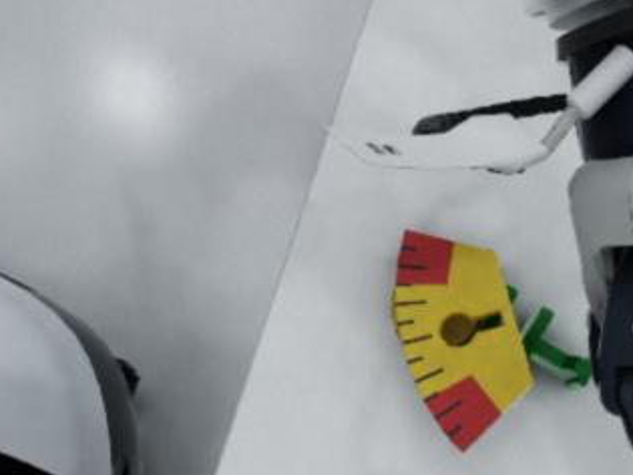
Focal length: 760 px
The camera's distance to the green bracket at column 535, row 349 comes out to 31.3 cm.
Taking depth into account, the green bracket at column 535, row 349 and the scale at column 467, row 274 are 4.5 cm apart.
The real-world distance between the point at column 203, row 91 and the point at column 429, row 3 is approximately 81.8 cm.
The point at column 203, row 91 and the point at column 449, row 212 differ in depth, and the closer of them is the point at column 449, row 212.
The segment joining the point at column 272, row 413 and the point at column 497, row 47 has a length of 20.4 cm.
